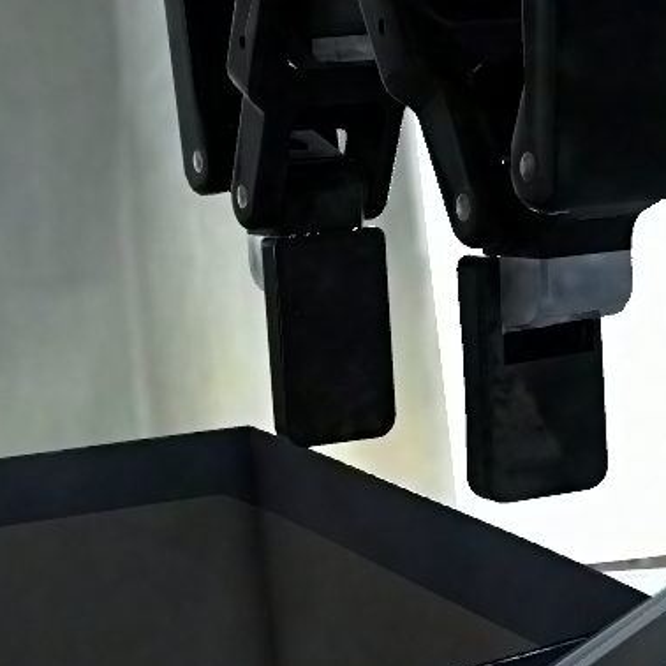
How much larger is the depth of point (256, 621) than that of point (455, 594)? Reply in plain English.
About 13.9 cm further away.

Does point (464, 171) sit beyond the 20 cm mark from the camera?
yes

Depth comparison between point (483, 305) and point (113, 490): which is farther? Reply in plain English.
I think point (113, 490).

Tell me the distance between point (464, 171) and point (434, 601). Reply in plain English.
Around 24.1 cm, point to point.

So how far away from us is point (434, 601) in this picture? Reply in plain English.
Point (434, 601) sits about 54.9 cm away.

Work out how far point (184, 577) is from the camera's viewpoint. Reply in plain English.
66.5 cm or so.

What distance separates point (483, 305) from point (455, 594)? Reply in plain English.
21.6 cm

